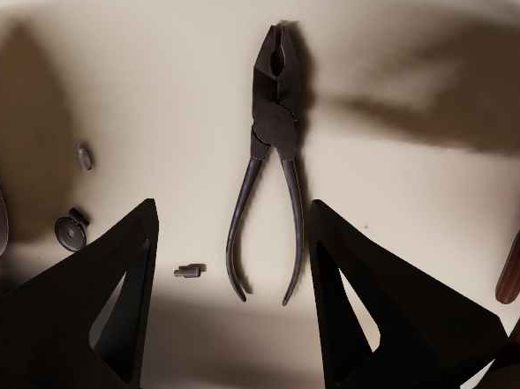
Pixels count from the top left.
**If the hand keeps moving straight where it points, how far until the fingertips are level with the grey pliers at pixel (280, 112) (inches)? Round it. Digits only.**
3

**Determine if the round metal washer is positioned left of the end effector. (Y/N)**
Y

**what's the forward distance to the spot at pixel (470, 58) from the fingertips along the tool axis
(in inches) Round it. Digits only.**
3

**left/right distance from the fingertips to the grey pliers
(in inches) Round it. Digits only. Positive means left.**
-1

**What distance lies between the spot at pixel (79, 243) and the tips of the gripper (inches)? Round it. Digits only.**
7

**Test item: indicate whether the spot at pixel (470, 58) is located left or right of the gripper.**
right

